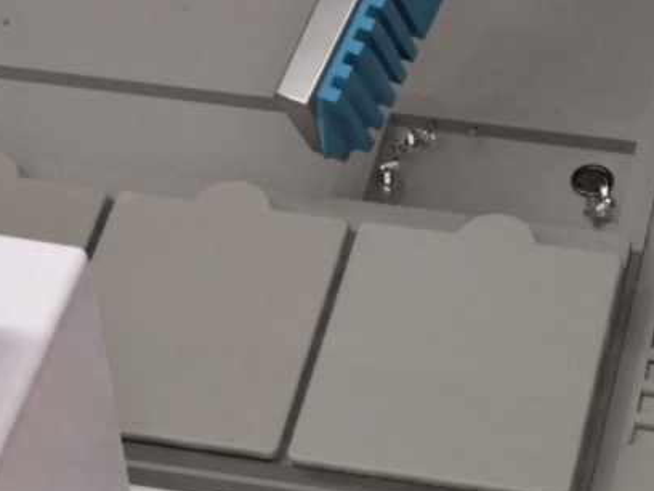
Find out if the surface at (196, 292) is farther than 30 cm from the camera
True or false?
Answer: true
Find out if the compartment lid at (385, 392) is farther than 80 cm from the camera
True or false?
Answer: false
Find out if the surface at (36, 129) is farther than 20 cm from the camera
True or false?
Answer: true
Find out if the surface at (254, 185) is farther than 70 cm from the camera
True or false?
Answer: false
Find out if the surface at (492, 281) is farther than 31 cm from the camera
True or false?
Answer: true
Find out if the surface at (467, 461) is farther than 100 cm from the camera
True or false?
Answer: false
Work out how far the surface at (396, 260) is from the camera's viewpoint. Reply in plain English.
Answer: I'd say 42.9 cm.
